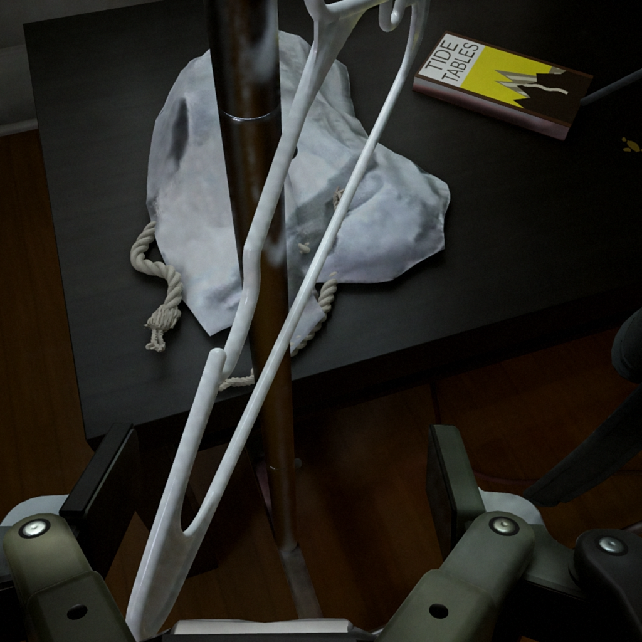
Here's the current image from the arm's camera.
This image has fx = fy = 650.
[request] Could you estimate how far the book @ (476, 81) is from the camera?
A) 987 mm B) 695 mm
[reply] B)
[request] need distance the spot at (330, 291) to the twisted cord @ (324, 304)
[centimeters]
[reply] 1.3 cm.
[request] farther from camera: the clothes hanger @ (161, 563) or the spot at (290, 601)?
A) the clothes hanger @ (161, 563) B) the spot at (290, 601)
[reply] B)
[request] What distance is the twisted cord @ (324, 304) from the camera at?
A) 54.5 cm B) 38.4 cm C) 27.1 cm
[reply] A)
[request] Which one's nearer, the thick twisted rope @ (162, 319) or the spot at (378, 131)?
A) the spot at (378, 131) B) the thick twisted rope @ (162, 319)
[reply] A)
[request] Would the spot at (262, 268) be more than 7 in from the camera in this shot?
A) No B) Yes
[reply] B)
